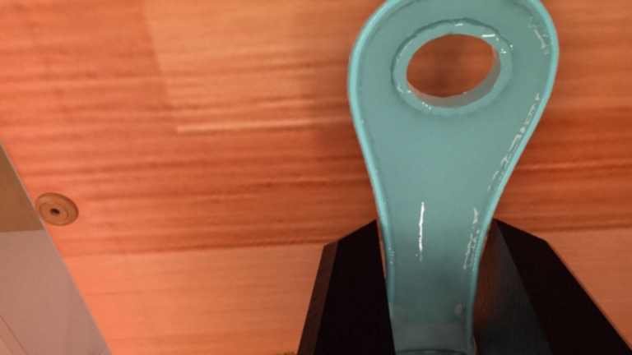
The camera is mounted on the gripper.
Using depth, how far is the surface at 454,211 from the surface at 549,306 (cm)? 2 centimetres
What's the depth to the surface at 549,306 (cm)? 7 centimetres
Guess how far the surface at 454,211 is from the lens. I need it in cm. 9 centimetres
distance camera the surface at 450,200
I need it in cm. 9 centimetres
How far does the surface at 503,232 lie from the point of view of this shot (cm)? 9 centimetres
